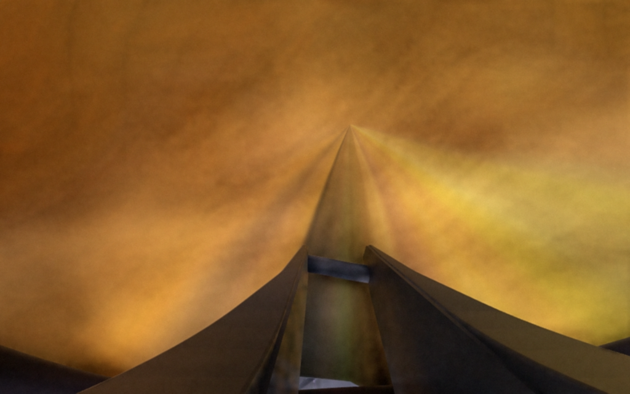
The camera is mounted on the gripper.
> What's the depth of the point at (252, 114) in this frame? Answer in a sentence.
The camera sees the point at (252, 114) at a depth of 5 inches.
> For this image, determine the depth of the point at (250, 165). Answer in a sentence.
From the viewpoint of this photo, the point at (250, 165) is 5 inches away.
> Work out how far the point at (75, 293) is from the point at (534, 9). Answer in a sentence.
Taking depth into account, the point at (75, 293) and the point at (534, 9) are 8 inches apart.
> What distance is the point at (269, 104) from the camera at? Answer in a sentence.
The point at (269, 104) lies at roughly 5 inches from the camera.
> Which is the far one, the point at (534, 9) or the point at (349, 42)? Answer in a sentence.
As for the point at (534, 9) and the point at (349, 42), the farther away is the point at (349, 42).
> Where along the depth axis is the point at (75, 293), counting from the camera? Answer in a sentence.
From the lens, the point at (75, 293) is about 3 inches away.
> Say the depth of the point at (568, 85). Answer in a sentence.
From the look of it, the point at (568, 85) is 3 inches from the camera.
